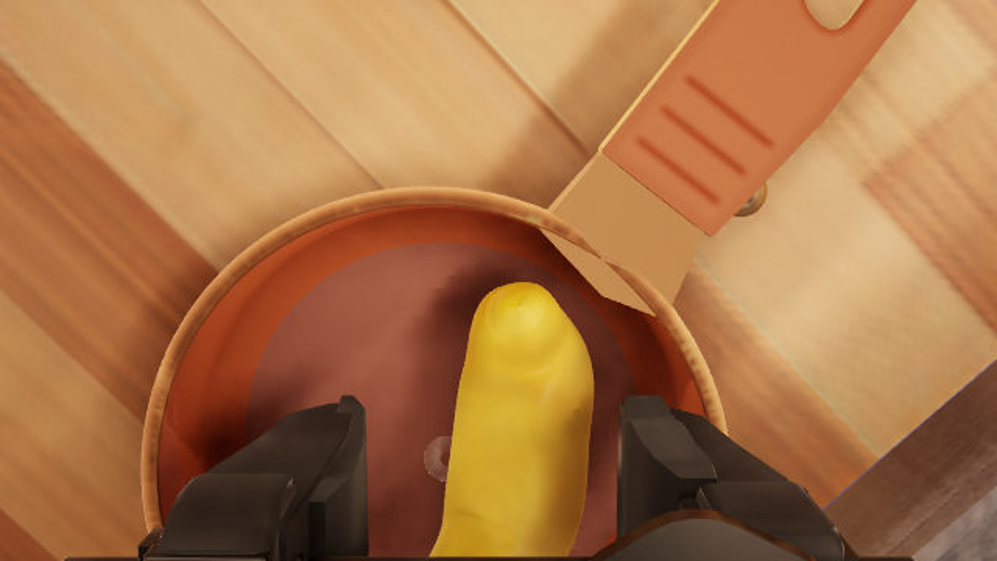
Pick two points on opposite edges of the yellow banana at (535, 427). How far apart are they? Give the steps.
Real size ≈ 2.2 cm
Edge pixels: (455, 414), (590, 437)
Size in pixels = √((590 − 455)² + (437 − 414)²) = 137 px
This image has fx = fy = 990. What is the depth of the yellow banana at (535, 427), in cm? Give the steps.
Depth = focal length × real size / size in pixels = 990 × 2.2 / 137 = 15.9 cm
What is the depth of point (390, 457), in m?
0.174
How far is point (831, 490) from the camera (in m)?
0.178
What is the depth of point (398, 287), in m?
0.169
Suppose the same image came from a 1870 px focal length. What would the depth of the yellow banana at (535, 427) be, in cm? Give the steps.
Depth = focal length × real size / size in pixels = 1870 × 2.2 / 137 = 30.0 cm
